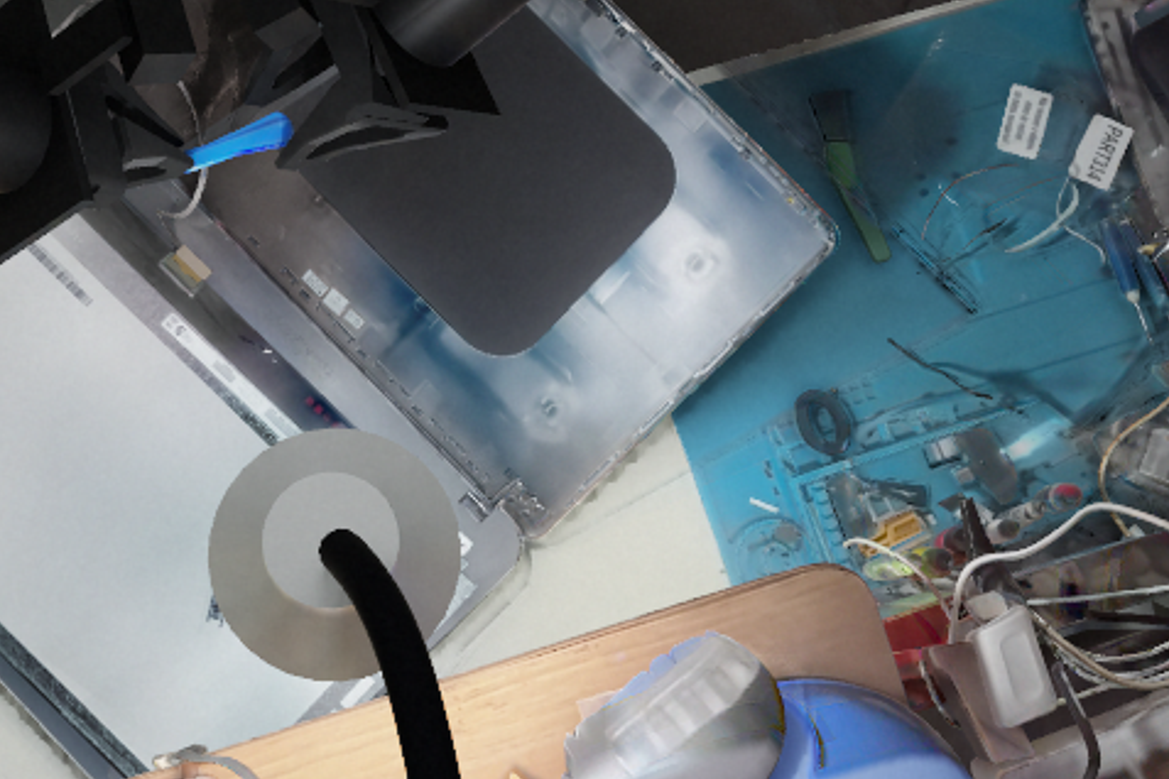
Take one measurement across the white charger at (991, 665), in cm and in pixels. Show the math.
Real size ≈ 5.3 cm
Edges: (936, 683), (1041, 651)
Apparent size = √((1041 - 936)² + (683 - 651)²) = 110 px
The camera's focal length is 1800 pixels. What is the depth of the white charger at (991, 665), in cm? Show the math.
Distance = focal length · real size / apparent size = 1800 · 5.3 / 110 = 86.7 cm
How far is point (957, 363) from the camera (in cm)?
104.3
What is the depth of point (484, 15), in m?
0.775
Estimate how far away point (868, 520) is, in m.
1.017
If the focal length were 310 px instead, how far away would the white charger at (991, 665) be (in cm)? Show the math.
Distance = focal length · real size / apparent size = 310 · 5.3 / 110 = 14.9 cm
